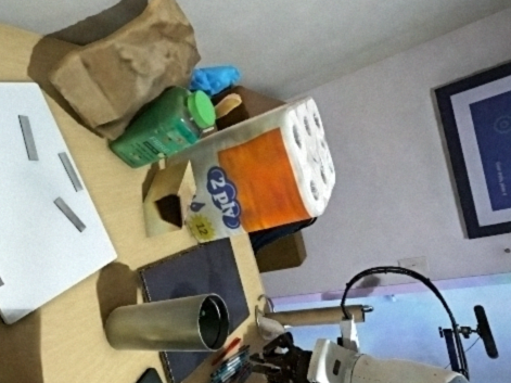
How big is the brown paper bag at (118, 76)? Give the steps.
Real size ≈ 23.1 cm
Edges: (73, 108), (191, 26)
Apparent size = √((191 - 73)² + (108 - 26)²) = 144 px
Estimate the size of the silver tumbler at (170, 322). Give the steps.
Real size ≈ 19.8 cm
Edges: (106, 322), (228, 322)
Apparent size = 228 - 106 = 122 px
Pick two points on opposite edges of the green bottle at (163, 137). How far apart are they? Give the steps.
Real size ≈ 8.4 cm
Edges: (144, 114), (176, 152)
Apparent size = √((176 - 144)² + (152 - 114)²) = 50 px
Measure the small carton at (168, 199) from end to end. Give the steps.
Real size ≈ 16.2 cm
Edges: (155, 235), (182, 161)
Apparent size = √((182 - 155)² + (235 - 161)²) = 79 px
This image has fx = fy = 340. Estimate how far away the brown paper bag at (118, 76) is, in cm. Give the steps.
Distance from the camera = focal length · real size / apparent size = 340 · 23.1 / 144 = 54.5 cm
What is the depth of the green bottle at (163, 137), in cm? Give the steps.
Distance from the camera = focal length · real size / apparent size = 340 · 8.4 / 50 = 57.1 cm
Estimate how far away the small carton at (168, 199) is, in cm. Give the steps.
Distance from the camera = focal length · real size / apparent size = 340 · 16.2 / 79 = 69.7 cm
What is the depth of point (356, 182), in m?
1.582
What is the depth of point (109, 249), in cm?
57.3
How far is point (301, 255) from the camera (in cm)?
169.9
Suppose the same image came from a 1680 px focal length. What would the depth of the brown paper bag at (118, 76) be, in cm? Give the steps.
Distance from the camera = focal length · real size / apparent size = 1680 · 23.1 / 144 = 269.5 cm
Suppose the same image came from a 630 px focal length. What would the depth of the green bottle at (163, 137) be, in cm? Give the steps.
Distance from the camera = focal length · real size / apparent size = 630 · 8.4 / 50 = 105.8 cm
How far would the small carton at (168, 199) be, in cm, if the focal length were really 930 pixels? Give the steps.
Distance from the camera = focal length · real size / apparent size = 930 · 16.2 / 79 = 190.7 cm
